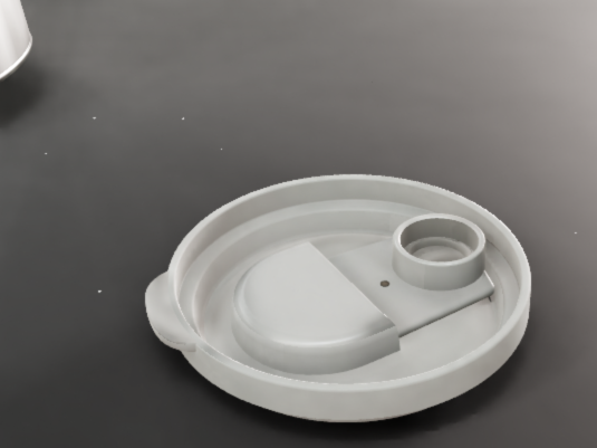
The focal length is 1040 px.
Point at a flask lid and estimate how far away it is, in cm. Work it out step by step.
Pixel: (374, 336)
Edge pixels: (145, 298), (529, 298)
Span in the image = 529 - 145 = 384 px
Real span ≈ 9.1 cm
Depth = focal length * real span / span in the image = 1040 * 9.1 / 384 = 24.6 cm
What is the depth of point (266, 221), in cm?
28.0
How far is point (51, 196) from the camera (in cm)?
30.9
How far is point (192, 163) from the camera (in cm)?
33.0
